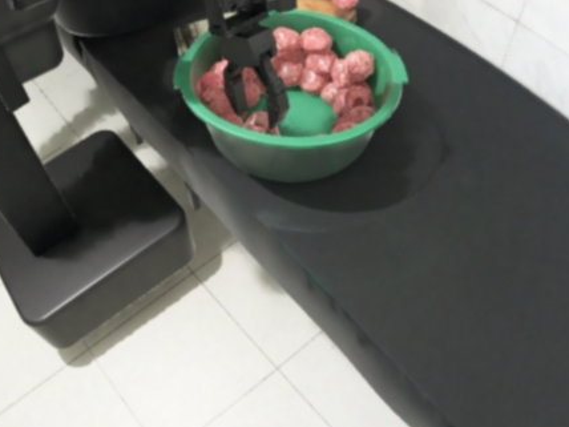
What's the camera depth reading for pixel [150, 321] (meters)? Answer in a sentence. Relative to the camera, pixel [150, 321] sits at a depth of 1.62 metres.
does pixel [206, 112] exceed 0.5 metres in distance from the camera Yep.
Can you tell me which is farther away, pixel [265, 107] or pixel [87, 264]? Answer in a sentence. As for pixel [265, 107] and pixel [87, 264], the farther away is pixel [87, 264].
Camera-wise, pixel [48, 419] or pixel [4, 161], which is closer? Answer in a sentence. Between pixel [48, 419] and pixel [4, 161], the one more in the foreground is pixel [4, 161].
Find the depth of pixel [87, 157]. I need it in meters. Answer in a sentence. The distance from the camera to pixel [87, 157] is 1.63 metres.
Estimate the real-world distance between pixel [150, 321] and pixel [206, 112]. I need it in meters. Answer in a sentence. Between pixel [150, 321] and pixel [206, 112], the distance is 1.01 metres.
